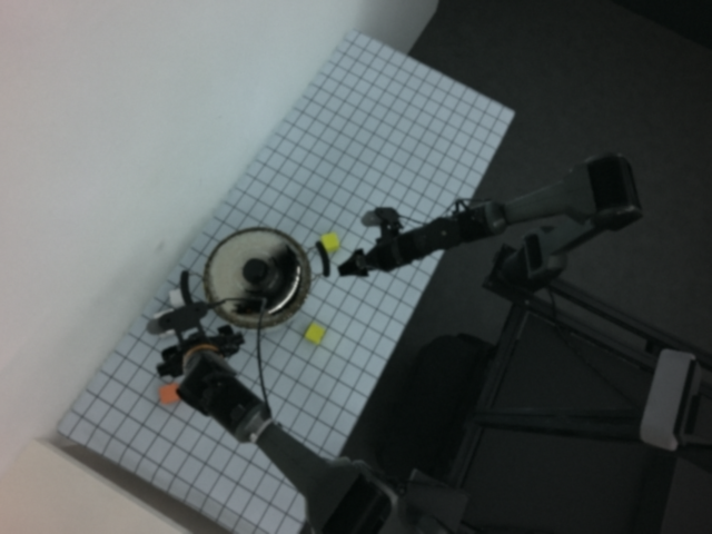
[INFO] pixel (417, 81) z distance from camera (inches): 49.1
[INFO] the silver pot at (185, 275) z distance from camera (inches): 34.2
[INFO] pixel (342, 307) z distance from camera (inches): 40.5
[INFO] pixel (273, 220) z distance from camera (inches): 42.5
[INFO] pixel (516, 532) z distance from camera (inches): 35.6
[INFO] pixel (559, 165) z distance from camera (inches): 82.9
[INFO] nearest pick (pixel (551, 164), pixel (542, 414)): pixel (542, 414)
[INFO] range the silver pot at (185, 275) to pixel (516, 532) (inches): 33.5
